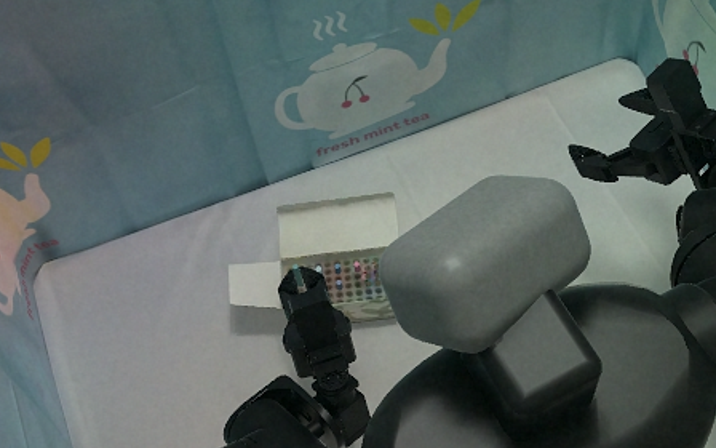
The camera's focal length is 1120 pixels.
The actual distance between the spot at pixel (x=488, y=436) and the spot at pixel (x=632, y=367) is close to 13.1 cm.
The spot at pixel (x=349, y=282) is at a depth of 158.4 cm.
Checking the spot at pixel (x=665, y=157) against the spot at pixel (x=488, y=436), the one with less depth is the spot at pixel (x=488, y=436).
